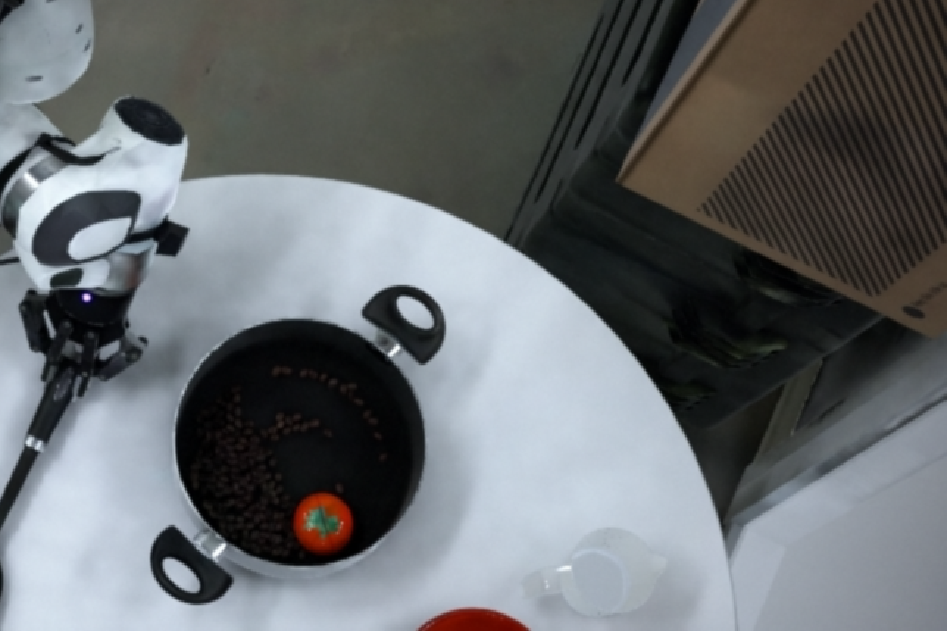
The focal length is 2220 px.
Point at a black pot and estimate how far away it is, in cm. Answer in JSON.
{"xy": [391, 481], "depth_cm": 219.8}
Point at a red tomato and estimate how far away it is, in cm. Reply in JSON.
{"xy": [325, 533], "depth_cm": 214.0}
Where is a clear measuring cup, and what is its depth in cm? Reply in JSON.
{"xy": [613, 564], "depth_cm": 219.2}
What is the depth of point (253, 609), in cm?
216.0
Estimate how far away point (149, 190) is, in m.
1.99
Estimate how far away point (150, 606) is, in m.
2.16
